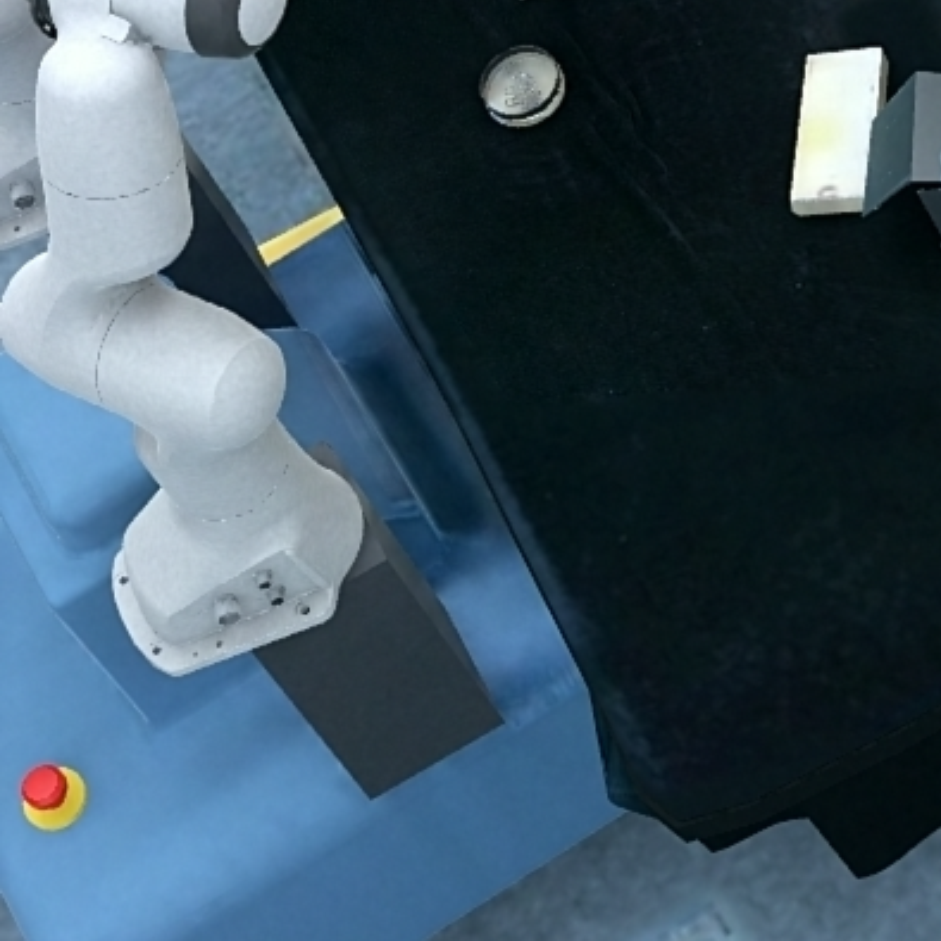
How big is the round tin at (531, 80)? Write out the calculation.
Actual size ≈ 7.4 cm
Endpoints: (486, 104), (559, 67)
Size in the image = √((559 − 486)² + (104 − 67)²) = 82 px
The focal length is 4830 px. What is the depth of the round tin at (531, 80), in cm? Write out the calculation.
Distance = focal length × actual size ÷ size in the image = 4830 × 7.4 ÷ 82 = 435.9 cm
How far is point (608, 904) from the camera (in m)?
4.675
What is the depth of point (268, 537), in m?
4.021
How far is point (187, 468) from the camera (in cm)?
390.1
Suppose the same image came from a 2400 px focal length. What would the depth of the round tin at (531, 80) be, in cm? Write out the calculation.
Distance = focal length × actual size ÷ size in the image = 2400 × 7.4 ÷ 82 = 216.6 cm
